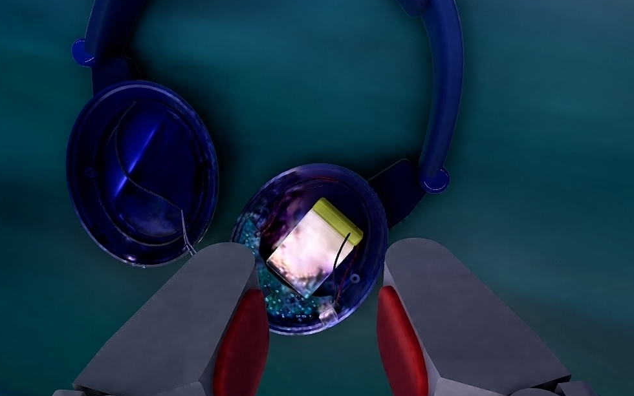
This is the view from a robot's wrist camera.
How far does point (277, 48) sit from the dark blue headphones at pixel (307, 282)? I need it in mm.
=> 109 millimetres.
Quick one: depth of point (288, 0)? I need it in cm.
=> 19.2 centimetres.
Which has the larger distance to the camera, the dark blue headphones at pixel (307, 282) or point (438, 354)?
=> The dark blue headphones at pixel (307, 282).
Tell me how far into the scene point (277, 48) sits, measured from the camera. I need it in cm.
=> 19.6 centimetres.
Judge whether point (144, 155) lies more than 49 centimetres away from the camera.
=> No.
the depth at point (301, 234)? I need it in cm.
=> 18.7 centimetres.
